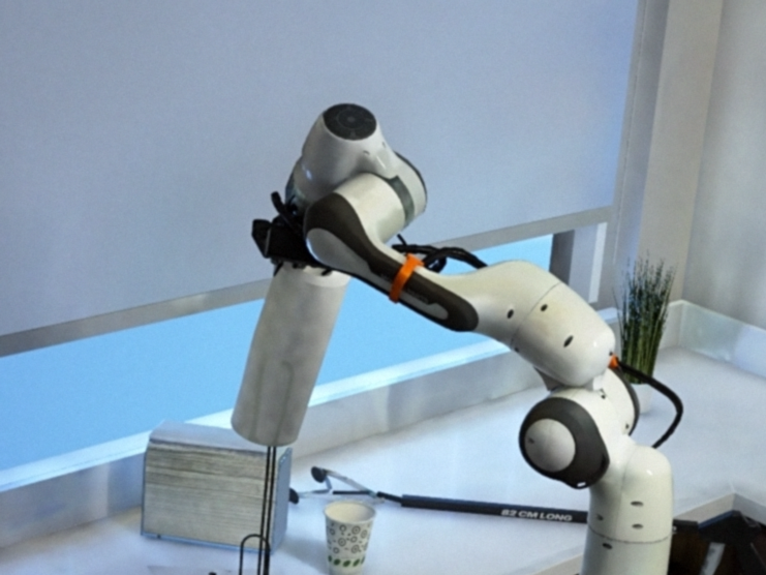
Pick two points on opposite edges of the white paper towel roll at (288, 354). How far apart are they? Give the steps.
Physical size ~ 10.7 cm
Opposite edges: (251, 342), (321, 365)
Size in pixels = sqrt((321 - 251)**2 + (365 - 342)**2) = 74 px
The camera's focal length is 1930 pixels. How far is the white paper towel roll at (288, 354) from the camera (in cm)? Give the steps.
Depth = focal length * physical size / size in pixels = 1930 * 10.7 / 74 = 279.1 cm
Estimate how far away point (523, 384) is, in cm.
413.7
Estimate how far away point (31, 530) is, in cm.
324.4
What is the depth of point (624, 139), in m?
4.301
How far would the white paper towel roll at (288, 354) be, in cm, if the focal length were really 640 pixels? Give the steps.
Depth = focal length * physical size / size in pixels = 640 * 10.7 / 74 = 92.5 cm
